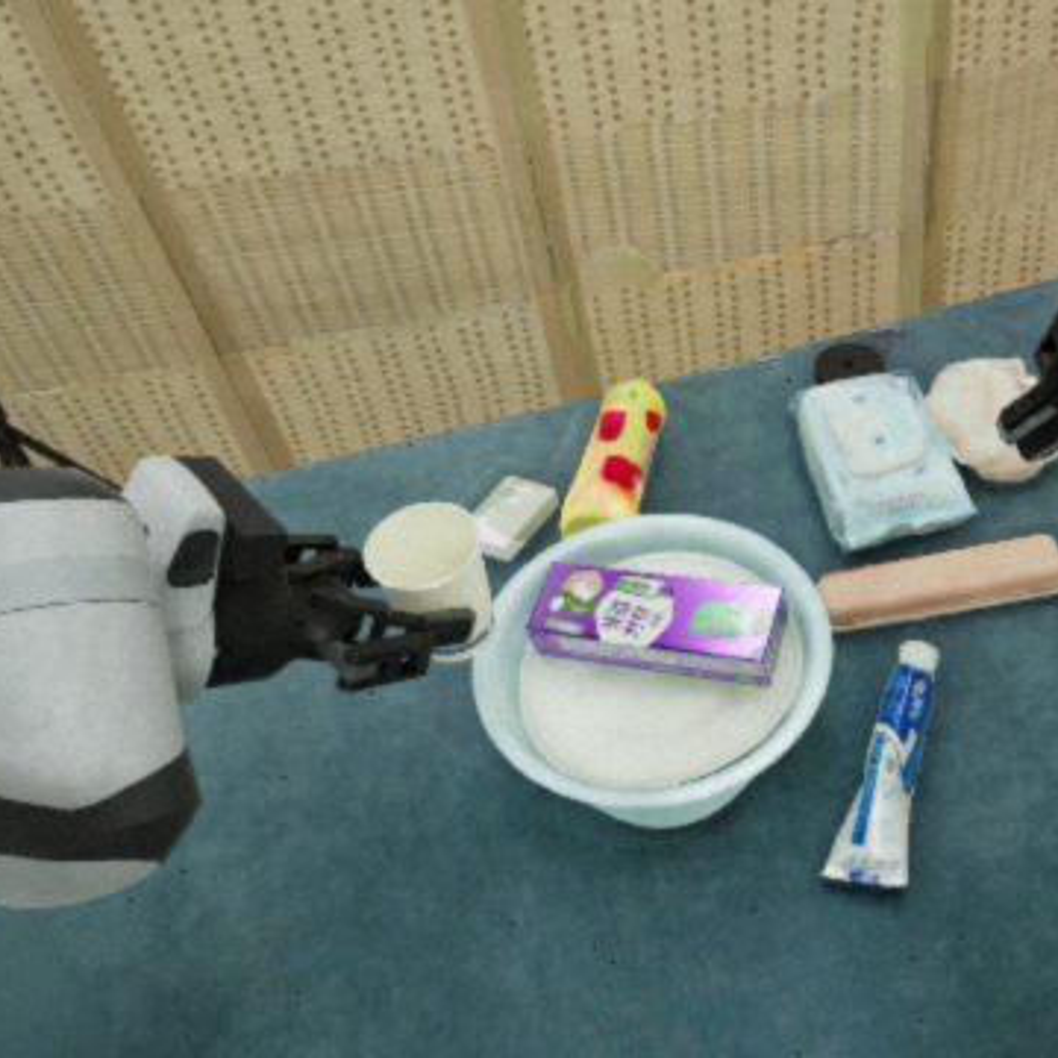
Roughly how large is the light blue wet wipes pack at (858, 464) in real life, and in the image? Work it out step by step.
True size ≈ 11.8 cm
Edge pixels: (811, 481), (940, 435)
Apparent size = √((940 − 811)² + (481 − 435)²) = 137 px
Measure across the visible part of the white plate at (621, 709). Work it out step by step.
True size ≈ 19.3 cm
Edge pixels: (523, 723), (796, 692)
Apparent size = √((796 − 523)² + (723 − 692)²) = 275 px
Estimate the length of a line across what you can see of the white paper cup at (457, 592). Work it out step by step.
True size ≈ 10.1 cm
Edge pixels: (396, 511), (491, 637)
Apparent size = √((491 − 396)² + (637 − 511)²) = 158 px
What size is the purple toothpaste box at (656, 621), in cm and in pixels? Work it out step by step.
True size ≈ 17.9 cm
Edge pixels: (534, 606), (781, 637)
Apparent size = √((781 − 534)² + (637 − 606)²) = 249 px
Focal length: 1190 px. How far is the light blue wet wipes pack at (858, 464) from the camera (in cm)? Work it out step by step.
Depth = focal length × true size ÷ apparent size = 1190 × 11.8 ÷ 137 = 102.5 cm
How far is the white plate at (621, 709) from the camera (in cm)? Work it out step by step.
Depth = focal length × true size ÷ apparent size = 1190 × 19.3 ÷ 275 = 83.5 cm
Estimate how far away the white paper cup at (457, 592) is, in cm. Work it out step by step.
Depth = focal length × true size ÷ apparent size = 1190 × 10.1 ÷ 158 = 76.1 cm
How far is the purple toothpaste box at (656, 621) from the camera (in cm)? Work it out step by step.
Depth = focal length × true size ÷ apparent size = 1190 × 17.9 ÷ 249 = 85.5 cm
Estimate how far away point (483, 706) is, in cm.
81.2
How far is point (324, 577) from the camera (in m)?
0.710
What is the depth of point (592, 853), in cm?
83.2
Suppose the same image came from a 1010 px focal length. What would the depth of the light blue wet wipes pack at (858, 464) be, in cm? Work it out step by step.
Depth = focal length × true size ÷ apparent size = 1010 × 11.8 ÷ 137 = 87.0 cm
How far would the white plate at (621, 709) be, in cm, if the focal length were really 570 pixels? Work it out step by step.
Depth = focal length × true size ÷ apparent size = 570 × 19.3 ÷ 275 = 40.0 cm
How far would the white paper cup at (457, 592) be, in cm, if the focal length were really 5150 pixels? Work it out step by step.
Depth = focal length × true size ÷ apparent size = 5150 × 10.1 ÷ 158 = 329.2 cm
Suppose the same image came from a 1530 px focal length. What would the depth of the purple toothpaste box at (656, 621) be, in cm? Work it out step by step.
Depth = focal length × true size ÷ apparent size = 1530 × 17.9 ÷ 249 = 110.0 cm
